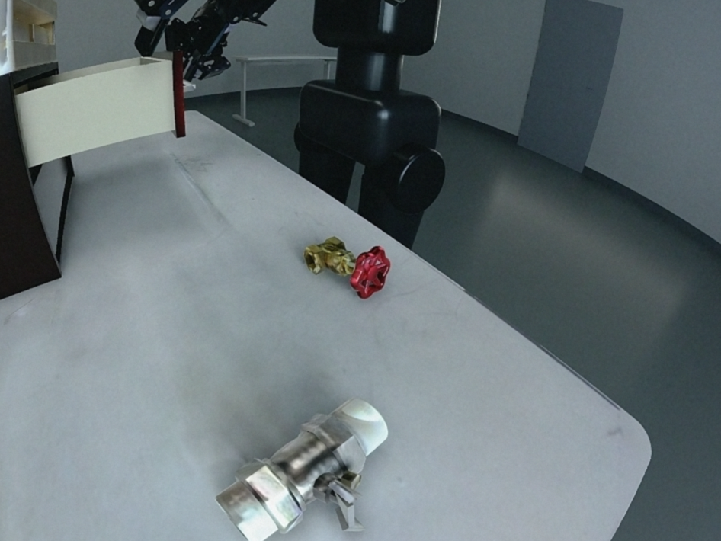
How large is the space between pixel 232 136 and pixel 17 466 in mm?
704

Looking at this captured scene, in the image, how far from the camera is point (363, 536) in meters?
0.16

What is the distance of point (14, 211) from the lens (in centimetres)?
23.1

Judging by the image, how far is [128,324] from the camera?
0.864ft

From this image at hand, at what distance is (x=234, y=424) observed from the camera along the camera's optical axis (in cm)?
21.0

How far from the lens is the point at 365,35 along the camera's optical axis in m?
0.49

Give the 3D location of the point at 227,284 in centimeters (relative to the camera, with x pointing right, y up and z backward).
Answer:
(-12.1, -1.3, -32.0)

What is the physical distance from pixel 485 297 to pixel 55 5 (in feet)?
5.59

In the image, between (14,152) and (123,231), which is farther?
(123,231)

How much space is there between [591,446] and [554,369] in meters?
0.08

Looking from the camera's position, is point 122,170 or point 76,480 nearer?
point 76,480

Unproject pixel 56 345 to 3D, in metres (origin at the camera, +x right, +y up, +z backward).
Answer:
(-0.255, -0.062, -0.229)

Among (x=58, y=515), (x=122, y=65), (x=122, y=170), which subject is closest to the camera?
(x=58, y=515)

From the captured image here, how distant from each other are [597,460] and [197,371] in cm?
29.5

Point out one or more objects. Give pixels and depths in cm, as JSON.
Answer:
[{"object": "silver metal valve", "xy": [269, 492], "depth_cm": 14.3}, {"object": "brass valve", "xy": [334, 262], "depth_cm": 32.8}]

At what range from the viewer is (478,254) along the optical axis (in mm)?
1862

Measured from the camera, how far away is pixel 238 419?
0.21 meters

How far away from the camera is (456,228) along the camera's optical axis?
6.795 ft
